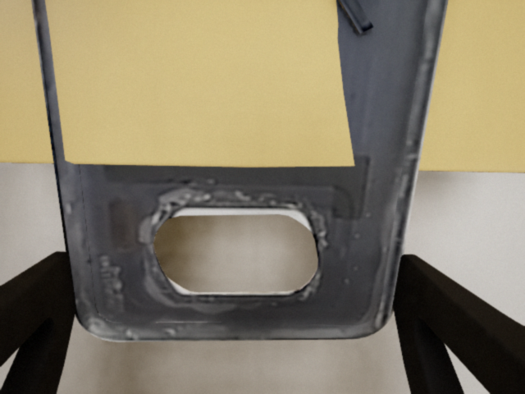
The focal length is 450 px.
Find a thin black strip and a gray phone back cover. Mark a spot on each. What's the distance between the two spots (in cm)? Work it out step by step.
Thin black strip: pixel (349, 6), depth ≈ 8.7 cm
Gray phone back cover: pixel (112, 234), depth ≈ 10.4 cm
Gap across the image ≈ 6.8 cm
Depth gap = 10.4 - 8.7 = 1.7 cm
Straight-line distance = sqrt(gap across the image^2 + depth gap^2) = sqrt(6.8^2 + 1.7^2) = 7.0 cm
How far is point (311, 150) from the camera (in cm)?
9.9
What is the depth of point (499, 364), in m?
0.070
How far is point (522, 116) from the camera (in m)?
0.099
